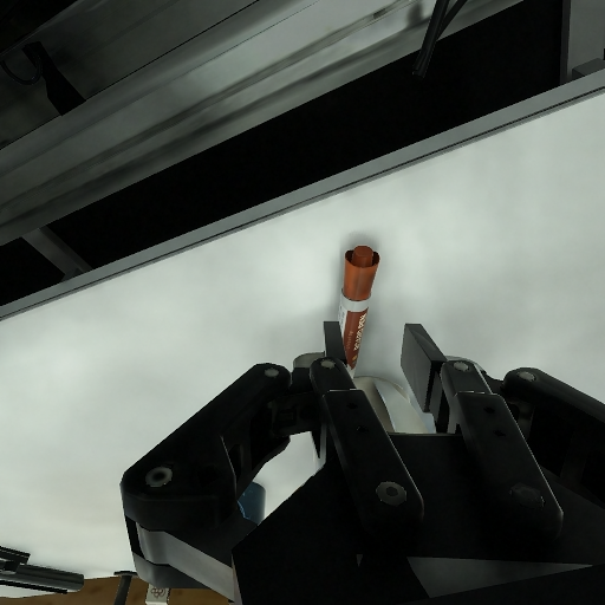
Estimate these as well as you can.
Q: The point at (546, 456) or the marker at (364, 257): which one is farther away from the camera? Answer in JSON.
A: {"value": "marker at (364, 257)"}
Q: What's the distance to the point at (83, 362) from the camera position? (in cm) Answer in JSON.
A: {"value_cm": 29.0}
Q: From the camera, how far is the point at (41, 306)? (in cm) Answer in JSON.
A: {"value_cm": 24.7}
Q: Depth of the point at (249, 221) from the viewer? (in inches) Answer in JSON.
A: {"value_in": 7.9}
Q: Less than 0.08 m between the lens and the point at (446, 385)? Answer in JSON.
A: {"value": false}
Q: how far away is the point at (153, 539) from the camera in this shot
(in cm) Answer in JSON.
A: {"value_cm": 7.9}
